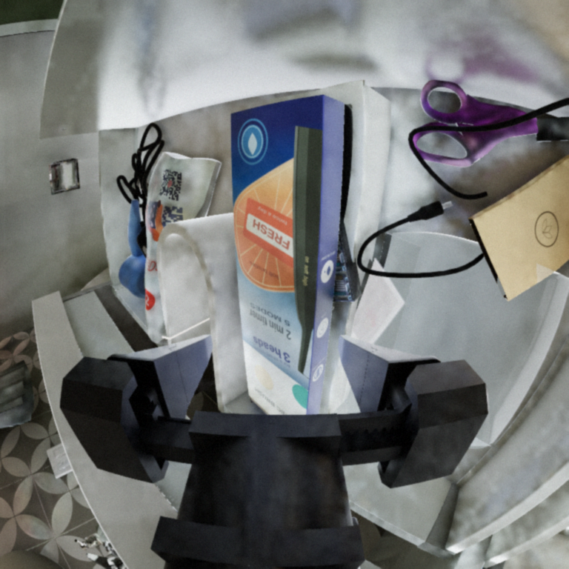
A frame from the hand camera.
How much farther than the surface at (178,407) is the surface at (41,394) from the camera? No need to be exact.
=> Estimated 58 centimetres.
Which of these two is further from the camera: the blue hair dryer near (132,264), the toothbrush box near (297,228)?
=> That would be the blue hair dryer.
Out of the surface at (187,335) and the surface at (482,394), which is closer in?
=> It's the surface at (482,394).
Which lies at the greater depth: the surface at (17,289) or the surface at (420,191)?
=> The surface at (17,289) is the farther one.
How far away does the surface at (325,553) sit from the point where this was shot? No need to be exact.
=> The camera is 4 centimetres from the surface at (325,553).
